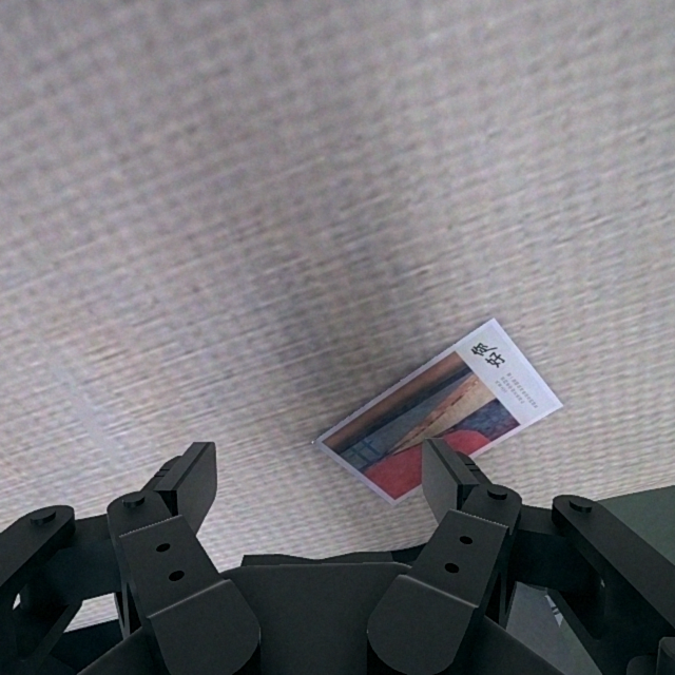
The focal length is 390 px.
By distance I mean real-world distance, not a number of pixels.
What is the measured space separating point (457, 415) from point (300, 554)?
0.617 feet

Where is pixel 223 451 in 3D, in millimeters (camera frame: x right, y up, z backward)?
(-78, -78, -265)

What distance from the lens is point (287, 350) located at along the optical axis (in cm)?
22.7

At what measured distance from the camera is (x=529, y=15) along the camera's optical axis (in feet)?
0.503

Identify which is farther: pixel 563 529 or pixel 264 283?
pixel 264 283

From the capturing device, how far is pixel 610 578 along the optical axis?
76 mm

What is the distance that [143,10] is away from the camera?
0.484 feet

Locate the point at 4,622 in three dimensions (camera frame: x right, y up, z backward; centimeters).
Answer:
(-6.1, -5.2, -7.1)

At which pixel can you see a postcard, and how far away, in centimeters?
(382,441), 26.2 centimeters

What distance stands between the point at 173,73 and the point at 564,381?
266 millimetres

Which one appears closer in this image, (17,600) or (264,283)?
(264,283)

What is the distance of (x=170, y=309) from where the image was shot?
21.0cm

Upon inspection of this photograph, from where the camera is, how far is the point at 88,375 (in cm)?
22.9

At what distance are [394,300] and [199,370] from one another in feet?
0.399

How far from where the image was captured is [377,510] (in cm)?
30.4

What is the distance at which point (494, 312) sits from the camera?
22.0 centimetres

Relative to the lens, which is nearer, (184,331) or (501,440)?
(184,331)

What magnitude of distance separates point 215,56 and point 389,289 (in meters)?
0.128
